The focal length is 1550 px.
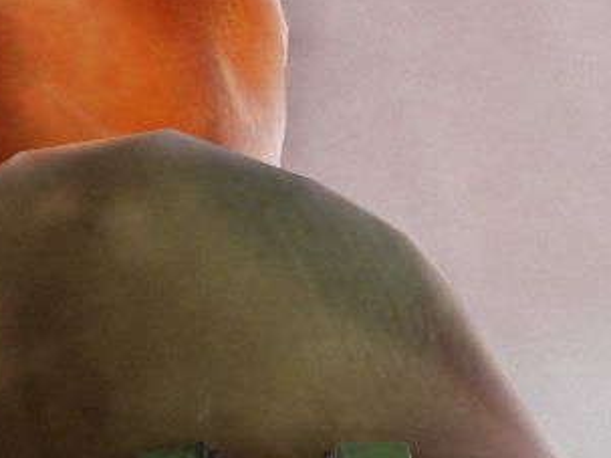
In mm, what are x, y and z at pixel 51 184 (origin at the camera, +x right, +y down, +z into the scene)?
(-28, -5, 168)

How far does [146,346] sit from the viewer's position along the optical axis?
0.527 ft

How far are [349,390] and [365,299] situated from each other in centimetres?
1.3

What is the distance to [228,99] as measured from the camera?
0.316 m

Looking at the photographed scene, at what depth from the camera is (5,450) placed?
15.9cm

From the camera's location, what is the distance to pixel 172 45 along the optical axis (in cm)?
31.1

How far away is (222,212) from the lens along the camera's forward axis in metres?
0.173

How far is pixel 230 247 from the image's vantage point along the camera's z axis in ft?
0.564

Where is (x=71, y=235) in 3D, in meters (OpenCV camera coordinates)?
(-0.025, 0.001, 0.164)

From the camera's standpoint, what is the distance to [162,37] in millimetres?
311

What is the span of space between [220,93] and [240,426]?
0.159 meters

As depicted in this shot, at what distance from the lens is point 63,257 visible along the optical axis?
0.532 ft

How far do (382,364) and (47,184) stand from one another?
1.81 inches

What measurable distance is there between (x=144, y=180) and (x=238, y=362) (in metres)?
0.023

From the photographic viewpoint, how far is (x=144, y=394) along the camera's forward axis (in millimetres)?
160

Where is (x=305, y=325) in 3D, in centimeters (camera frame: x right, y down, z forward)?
(0.0, 1.1, 17.6)
